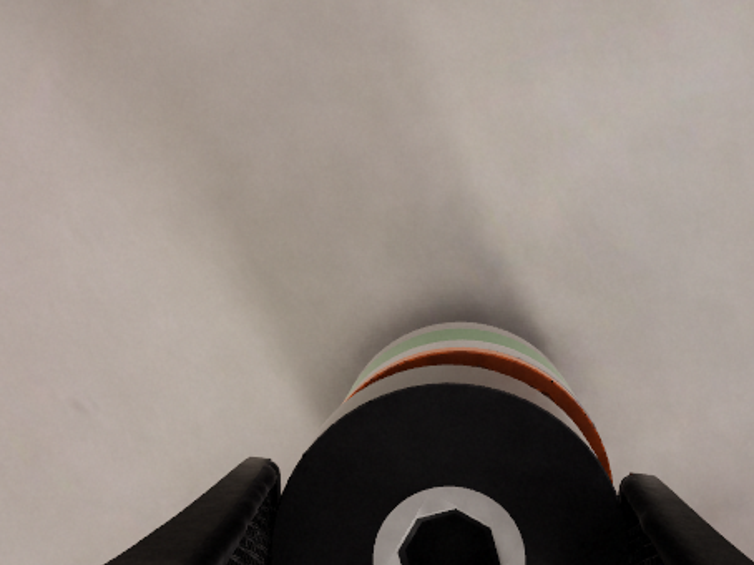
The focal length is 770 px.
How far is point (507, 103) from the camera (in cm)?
16.0
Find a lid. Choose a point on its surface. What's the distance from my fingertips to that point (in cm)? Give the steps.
Where the fingertips would meet: at (449, 516), depth ≈ 12.2 cm
Lid: at (467, 515), depth ≈ 11.1 cm
Ahead = object depth − fingertip depth = 11.1 − 12.2 = -1.1 cm
Right of the fingertips ≈ 0.2 cm
Down from the fingertips ≈ -0.3 cm
Straight-line distance = √(ahead² + right² + down²) = √((-1.1)² + 0.2² + (-0.3)²) = 1.2 cm
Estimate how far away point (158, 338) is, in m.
0.167
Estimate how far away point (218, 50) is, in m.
0.160
